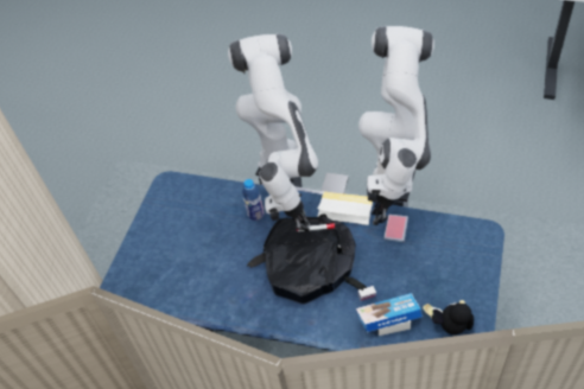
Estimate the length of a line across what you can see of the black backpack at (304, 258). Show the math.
Actual size ~ 36.2 cm
Endpoints: (265, 268), (355, 246)
Size in pixels = sqrt((355 - 265)**2 + (268 - 246)**2) = 93 px
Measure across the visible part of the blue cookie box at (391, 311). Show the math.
Actual size ~ 21.3 cm
Endpoints: (360, 320), (417, 304)
Size in pixels = sqrt((417 - 360)**2 + (320 - 304)**2) = 59 px
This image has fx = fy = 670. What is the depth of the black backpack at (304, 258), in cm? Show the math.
Distance from the camera = focal length * actual size / size in pixels = 670 * 36.2 / 93 = 260.8 cm
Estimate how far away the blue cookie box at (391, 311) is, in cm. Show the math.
Distance from the camera = focal length * actual size / size in pixels = 670 * 21.3 / 59 = 241.9 cm
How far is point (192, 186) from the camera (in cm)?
286.5
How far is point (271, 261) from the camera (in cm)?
254.8
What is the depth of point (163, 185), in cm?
287.0
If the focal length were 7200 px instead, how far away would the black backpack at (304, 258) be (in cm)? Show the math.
Distance from the camera = focal length * actual size / size in pixels = 7200 * 36.2 / 93 = 2802.6 cm
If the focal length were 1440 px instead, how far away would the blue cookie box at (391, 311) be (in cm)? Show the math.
Distance from the camera = focal length * actual size / size in pixels = 1440 * 21.3 / 59 = 519.9 cm
